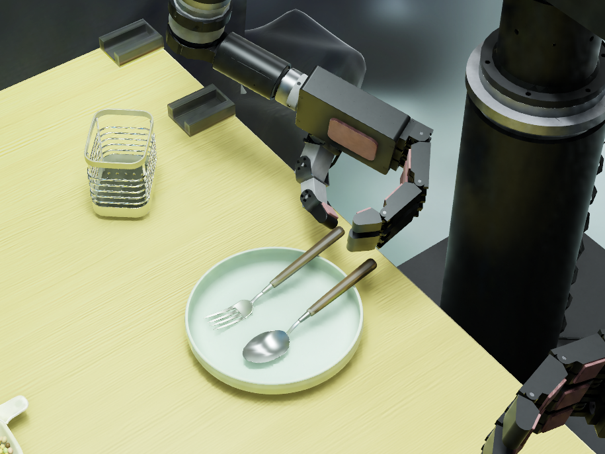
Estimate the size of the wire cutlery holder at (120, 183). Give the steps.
True size ≈ 13.9 cm
Edges: (120, 108), (120, 216)
Apparent size = 216 − 108 = 108 px
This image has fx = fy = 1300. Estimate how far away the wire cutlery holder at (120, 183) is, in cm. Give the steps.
Depth = focal length × true size / apparent size = 1300 × 13.9 / 108 = 167.3 cm
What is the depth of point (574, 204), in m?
1.549
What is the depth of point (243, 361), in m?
1.512
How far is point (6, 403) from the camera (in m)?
1.438
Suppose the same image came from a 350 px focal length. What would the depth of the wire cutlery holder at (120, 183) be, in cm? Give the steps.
Depth = focal length × true size / apparent size = 350 × 13.9 / 108 = 45.0 cm
